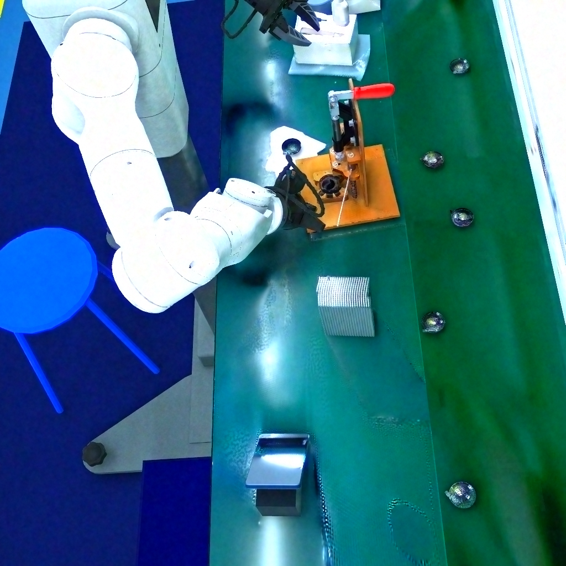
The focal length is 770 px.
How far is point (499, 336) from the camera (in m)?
1.385
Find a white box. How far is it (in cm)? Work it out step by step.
Position in the image: (347, 45)
Edges: (324, 63), (327, 14)
Size in the image = √((327 - 324)² + (63 - 14)²) = 49 px
Real size ≈ 10.7 cm
Distance = focal length · real size / size in the image = 770 · 10.7 / 49 = 168.1 cm
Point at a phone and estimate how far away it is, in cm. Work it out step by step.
Position in the image: (279, 454)
Edges: (252, 460), (304, 461)
Size in the image = √((304 - 252)² + (461 - 460)²) = 52 px
Real size ≈ 8.8 cm
Distance = focal length · real size / size in the image = 770 · 8.8 / 52 = 130.3 cm
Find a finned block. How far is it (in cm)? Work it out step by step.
Position in the image: (346, 293)
Edges: (317, 305), (373, 305)
Size in the image = 373 - 317 = 56 px
Real size ≈ 9.6 cm
Distance = focal length · real size / size in the image = 770 · 9.6 / 56 = 132.0 cm
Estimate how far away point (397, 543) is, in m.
1.237
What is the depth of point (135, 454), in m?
2.101
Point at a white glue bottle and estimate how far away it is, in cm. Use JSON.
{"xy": [342, 6], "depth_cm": 167.6}
